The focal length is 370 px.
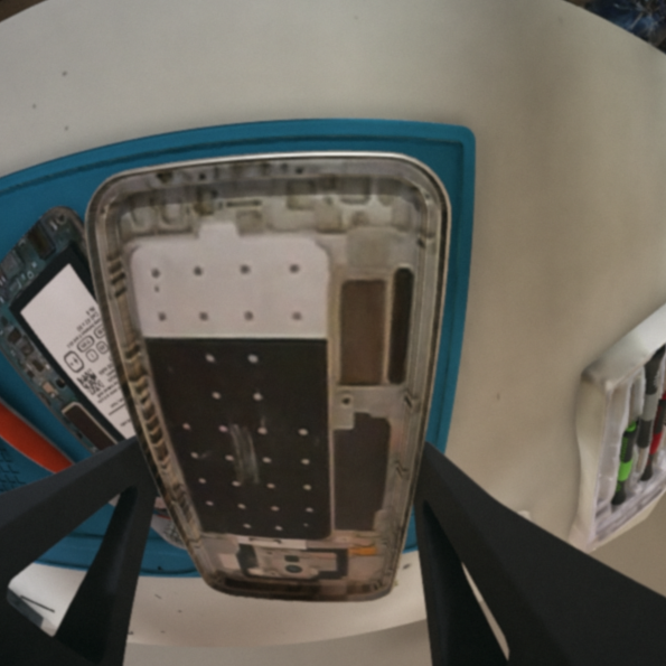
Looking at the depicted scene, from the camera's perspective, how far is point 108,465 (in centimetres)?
6.9

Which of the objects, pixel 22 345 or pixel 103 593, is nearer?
pixel 103 593

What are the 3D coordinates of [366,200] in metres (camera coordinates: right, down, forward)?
(0.006, -0.024, 0.065)

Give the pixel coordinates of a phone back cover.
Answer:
(266,343)

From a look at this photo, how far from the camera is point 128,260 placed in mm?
70

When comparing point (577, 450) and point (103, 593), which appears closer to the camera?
point (103, 593)

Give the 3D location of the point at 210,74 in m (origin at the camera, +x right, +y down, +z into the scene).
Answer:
(-0.039, -0.081, 0.093)

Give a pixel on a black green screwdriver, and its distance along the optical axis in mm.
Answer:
[626, 449], 189 mm

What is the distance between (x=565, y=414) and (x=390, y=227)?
0.181m

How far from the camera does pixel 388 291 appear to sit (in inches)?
2.85

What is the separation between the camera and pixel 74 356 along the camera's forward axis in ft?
0.378

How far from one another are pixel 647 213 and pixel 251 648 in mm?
1488

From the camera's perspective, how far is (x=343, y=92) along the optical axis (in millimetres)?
102

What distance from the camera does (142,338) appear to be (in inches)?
3.05

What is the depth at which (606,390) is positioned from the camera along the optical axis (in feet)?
0.493

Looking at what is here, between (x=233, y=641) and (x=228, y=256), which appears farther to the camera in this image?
(x=233, y=641)

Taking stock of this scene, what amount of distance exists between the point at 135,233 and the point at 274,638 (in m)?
0.345

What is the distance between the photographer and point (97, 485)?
0.064 meters

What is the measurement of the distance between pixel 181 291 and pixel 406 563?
9.22 inches
